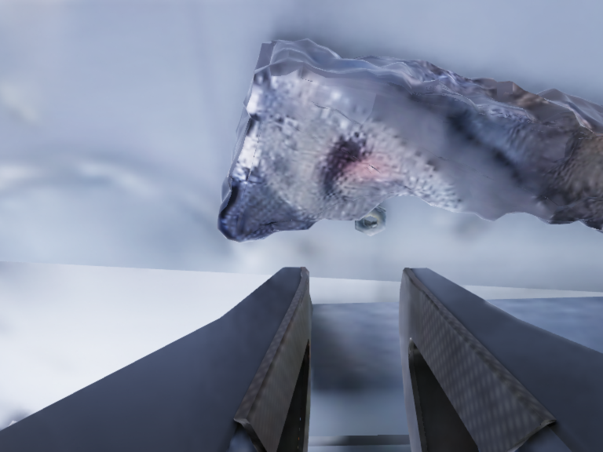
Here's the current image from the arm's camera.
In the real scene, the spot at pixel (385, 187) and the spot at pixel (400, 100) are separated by 2.0 centimeters, point to point.
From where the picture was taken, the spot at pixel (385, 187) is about 10.9 centimeters away.
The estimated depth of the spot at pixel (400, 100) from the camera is 9.6 centimeters.
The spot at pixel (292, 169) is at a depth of 10.6 centimeters.
